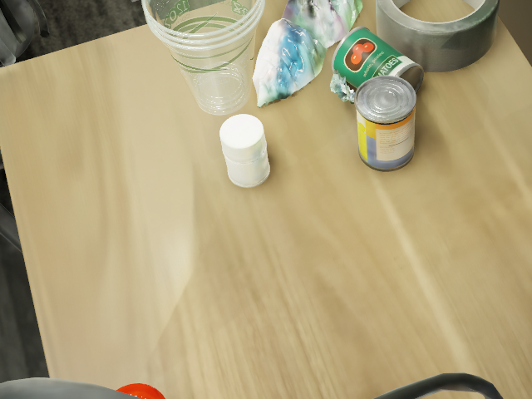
Q1. Tell me how long the white jar is, end to end. In cm, please. Digits only.
A1. 6.2

Q2. Can the hand, opened 7 cm, get around the tin can at (391, 129)? Write 1 for yes and 0 for no.
A2. 1

Q3. What length does the tin can at (391, 129) have? In cm, please. Digits only.
A3. 7.8

Q4. How far apart are the clear plastic cup at (220, 65) and the crumpled plastic wrapper at (307, 32) in real space, point to point? In cm, please. Digits only.
A4. 11.6

Q5. Grasp planning: width of the white jar? In cm, please. Digits only.
A5. 3.5

Q6. Please tell me the depth of the crumpled plastic wrapper as seen from the camera. In cm, please. Digits only.
A6. 94.7

